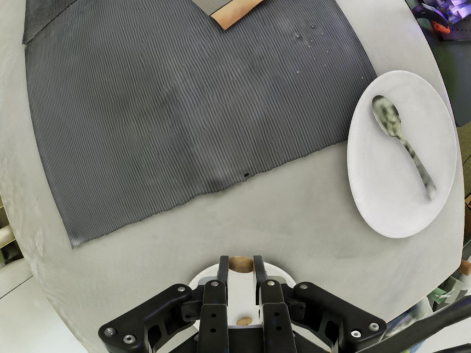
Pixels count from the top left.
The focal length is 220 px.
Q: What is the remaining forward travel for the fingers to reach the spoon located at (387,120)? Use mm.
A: Estimated 47 mm.
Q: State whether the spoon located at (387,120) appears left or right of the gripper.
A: Should be right.
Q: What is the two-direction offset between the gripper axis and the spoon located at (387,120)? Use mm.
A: Shift 160 mm to the right and 127 mm up.
